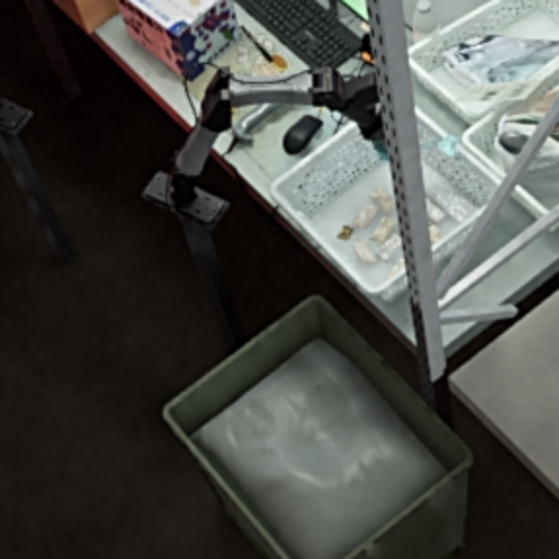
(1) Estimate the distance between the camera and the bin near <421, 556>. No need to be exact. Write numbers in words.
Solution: twelve feet
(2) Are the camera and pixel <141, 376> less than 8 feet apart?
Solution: no
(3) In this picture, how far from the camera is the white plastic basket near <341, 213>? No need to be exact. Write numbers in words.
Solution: twelve feet
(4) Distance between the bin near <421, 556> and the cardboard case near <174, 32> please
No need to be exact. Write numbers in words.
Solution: five feet
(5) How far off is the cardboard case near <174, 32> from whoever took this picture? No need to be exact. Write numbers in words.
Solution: twelve feet
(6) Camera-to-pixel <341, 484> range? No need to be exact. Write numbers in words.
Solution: twelve feet
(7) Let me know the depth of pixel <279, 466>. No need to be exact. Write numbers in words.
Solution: twelve feet
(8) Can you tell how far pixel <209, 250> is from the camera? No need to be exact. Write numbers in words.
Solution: thirteen feet
